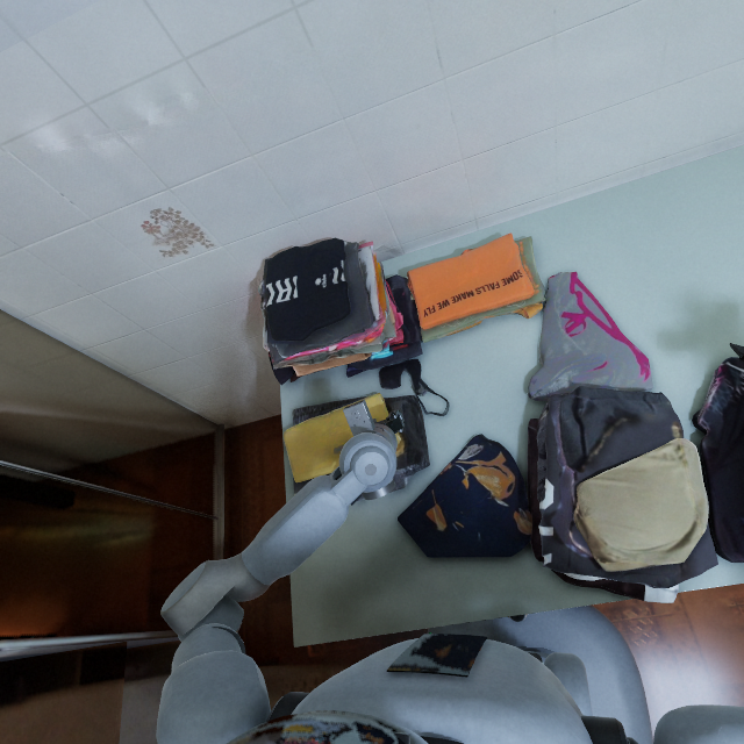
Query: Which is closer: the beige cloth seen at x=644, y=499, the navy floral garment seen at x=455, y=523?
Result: The beige cloth seen at x=644, y=499 and the navy floral garment seen at x=455, y=523 differ in depth, and the closer of them is the beige cloth.
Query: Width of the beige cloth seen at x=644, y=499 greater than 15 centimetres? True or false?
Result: True
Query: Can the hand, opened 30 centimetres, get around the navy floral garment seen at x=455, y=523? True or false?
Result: True
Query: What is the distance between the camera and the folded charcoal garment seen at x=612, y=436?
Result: The folded charcoal garment seen at x=612, y=436 lies at roughly 90.3 centimetres from the camera.
